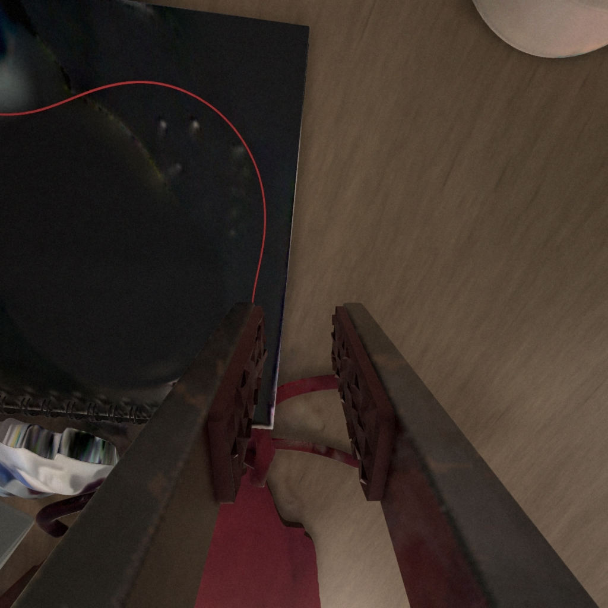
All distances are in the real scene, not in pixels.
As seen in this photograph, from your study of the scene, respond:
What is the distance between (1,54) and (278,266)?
0.132 metres

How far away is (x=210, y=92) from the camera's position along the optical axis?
0.341ft

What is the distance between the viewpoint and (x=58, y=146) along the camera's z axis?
0.358 ft

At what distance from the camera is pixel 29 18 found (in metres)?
0.097

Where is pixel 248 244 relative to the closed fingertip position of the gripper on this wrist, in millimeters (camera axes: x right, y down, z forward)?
(-24, -36, 49)

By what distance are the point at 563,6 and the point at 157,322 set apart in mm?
202

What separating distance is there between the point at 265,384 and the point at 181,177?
109 mm

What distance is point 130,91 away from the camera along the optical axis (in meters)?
0.104

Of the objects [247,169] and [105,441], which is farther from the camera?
[105,441]

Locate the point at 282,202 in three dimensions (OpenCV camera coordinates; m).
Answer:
(-0.010, -0.045, 0.116)

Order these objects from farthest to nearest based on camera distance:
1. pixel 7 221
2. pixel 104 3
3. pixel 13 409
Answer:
pixel 13 409, pixel 7 221, pixel 104 3

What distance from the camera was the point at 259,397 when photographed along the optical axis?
0.146m

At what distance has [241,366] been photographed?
0.143ft

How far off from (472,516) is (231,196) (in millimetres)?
123

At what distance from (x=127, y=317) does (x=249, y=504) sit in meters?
0.143

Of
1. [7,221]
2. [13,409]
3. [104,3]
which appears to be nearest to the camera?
[104,3]

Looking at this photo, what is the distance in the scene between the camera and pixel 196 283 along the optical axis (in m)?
0.127

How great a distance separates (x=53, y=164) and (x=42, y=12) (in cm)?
5.2

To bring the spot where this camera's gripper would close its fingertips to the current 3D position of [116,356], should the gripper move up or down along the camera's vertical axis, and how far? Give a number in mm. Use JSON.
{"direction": "down", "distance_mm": 20}

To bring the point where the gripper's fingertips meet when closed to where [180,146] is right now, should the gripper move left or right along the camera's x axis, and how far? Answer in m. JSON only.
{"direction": "left", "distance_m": 0.050}

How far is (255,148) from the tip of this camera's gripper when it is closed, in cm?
8.5

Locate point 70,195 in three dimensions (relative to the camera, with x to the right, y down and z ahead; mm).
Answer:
(-103, -48, 115)

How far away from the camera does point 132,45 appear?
9.9cm

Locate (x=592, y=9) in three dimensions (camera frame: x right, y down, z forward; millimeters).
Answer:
(96, -98, 87)

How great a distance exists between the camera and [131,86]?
0.339ft

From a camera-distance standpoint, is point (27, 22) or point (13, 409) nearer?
point (27, 22)
